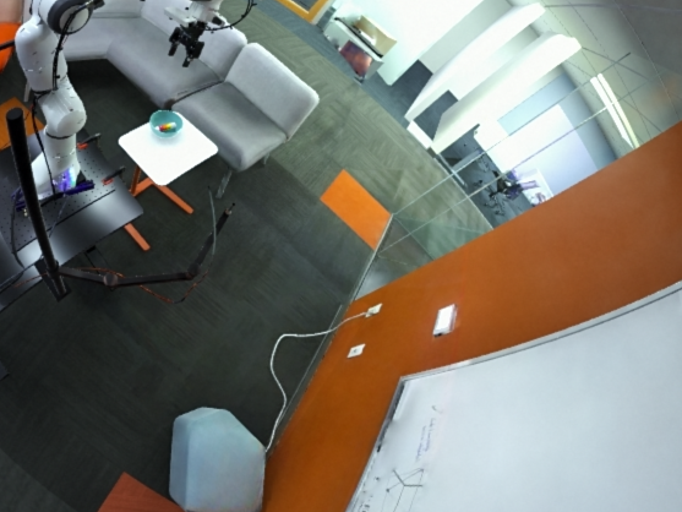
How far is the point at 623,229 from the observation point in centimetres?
88.4

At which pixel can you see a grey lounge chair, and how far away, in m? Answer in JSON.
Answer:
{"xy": [255, 102], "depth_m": 2.228}

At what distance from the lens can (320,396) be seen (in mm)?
1744

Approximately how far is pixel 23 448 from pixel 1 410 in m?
0.22

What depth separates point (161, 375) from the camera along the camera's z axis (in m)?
1.52

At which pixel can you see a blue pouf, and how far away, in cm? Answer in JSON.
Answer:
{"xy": [207, 472], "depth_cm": 111.0}

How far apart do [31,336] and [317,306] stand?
1.85 metres

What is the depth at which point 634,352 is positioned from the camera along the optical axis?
1.973 feet

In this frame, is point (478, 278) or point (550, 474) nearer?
point (550, 474)

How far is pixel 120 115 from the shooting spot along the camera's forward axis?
1.98 metres

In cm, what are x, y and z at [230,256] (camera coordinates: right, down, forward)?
(-71.2, -0.2, 209.1)

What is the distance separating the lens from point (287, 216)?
2530 mm

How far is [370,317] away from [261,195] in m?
1.23

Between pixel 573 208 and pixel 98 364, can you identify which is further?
pixel 98 364

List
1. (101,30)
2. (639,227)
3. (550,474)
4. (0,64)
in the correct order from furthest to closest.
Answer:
(101,30) → (0,64) → (639,227) → (550,474)

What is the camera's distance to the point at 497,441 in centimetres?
76.0

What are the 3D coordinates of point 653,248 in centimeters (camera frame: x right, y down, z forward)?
(98.2, -5.5, 73.4)

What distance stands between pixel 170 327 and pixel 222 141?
115.6cm

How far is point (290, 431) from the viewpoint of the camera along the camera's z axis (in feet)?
5.47
